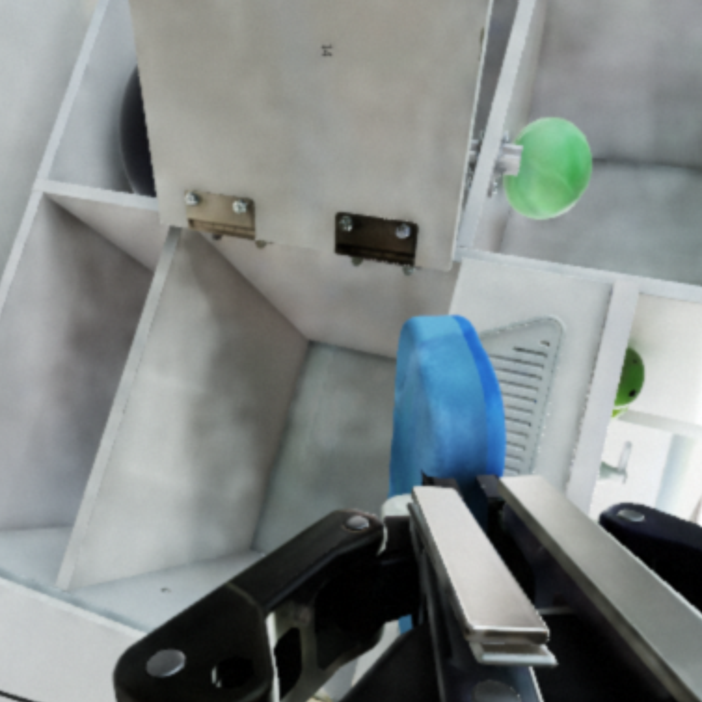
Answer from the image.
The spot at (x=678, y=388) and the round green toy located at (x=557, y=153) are 20.0 cm apart.
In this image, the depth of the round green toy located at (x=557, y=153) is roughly 38.6 cm.
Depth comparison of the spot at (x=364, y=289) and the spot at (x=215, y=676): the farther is the spot at (x=364, y=289).
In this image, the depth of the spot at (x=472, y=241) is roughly 31.8 cm.
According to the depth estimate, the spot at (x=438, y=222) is 29.6 cm from the camera.
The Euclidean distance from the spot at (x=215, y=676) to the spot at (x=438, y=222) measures 25.6 cm.
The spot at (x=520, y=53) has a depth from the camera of 34.2 cm.
